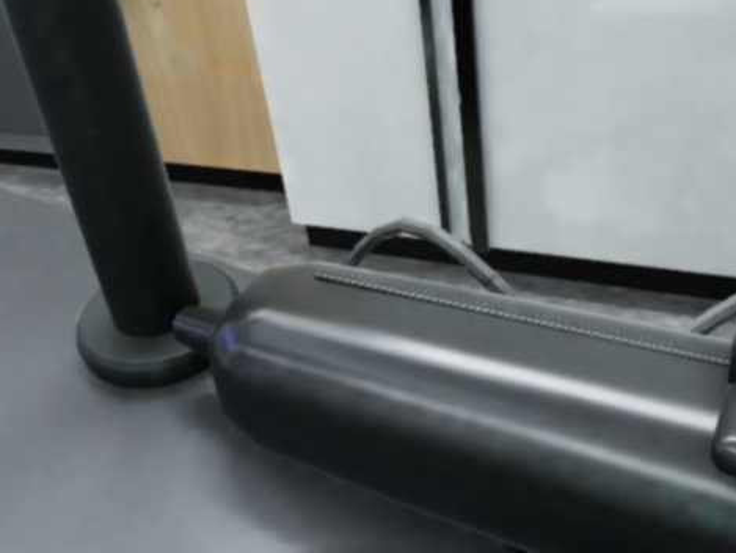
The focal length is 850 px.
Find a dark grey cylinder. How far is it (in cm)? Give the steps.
Pixel: (311, 373)
Endpoints: (489, 537), (502, 295)
Apparent size = √((502 − 489)² + (537 − 295)²) = 242 px
Real size ≈ 4.8 cm
Depth = focal length × real size ÷ apparent size = 850 × 4.8 ÷ 242 = 16.9 cm
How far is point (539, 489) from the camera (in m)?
0.155
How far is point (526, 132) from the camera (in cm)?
124.7
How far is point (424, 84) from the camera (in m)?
1.281
